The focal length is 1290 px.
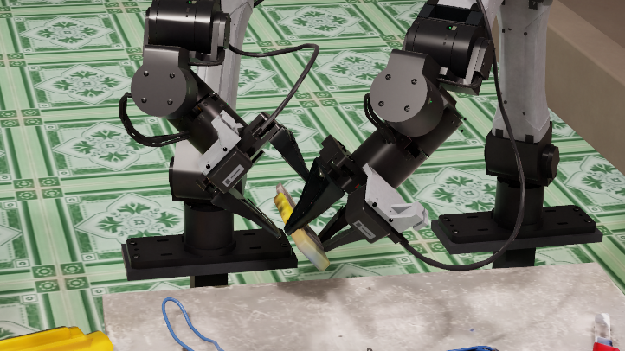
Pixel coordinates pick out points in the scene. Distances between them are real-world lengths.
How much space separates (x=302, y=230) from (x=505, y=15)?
1.314ft

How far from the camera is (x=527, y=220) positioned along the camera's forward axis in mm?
1662

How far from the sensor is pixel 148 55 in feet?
4.173

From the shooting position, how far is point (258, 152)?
4.402 feet

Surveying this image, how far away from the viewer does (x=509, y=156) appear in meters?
1.610

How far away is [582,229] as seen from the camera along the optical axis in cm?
168.2

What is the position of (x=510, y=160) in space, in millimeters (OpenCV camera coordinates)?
(248, -19, 1613)

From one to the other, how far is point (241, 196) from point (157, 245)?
25.9 cm

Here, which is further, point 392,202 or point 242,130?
point 242,130

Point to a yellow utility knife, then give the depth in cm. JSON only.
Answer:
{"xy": [310, 238], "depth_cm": 129.7}

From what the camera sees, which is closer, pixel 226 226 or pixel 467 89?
pixel 467 89

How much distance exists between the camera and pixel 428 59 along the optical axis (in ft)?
3.974

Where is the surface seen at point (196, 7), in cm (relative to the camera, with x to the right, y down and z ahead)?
(-12.2, -17.6, 134.4)

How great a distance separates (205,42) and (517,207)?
1.701ft

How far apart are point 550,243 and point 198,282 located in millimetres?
459

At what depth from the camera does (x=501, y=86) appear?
1567 mm

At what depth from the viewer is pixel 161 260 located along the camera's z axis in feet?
5.112

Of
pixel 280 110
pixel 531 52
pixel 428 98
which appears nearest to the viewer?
pixel 428 98
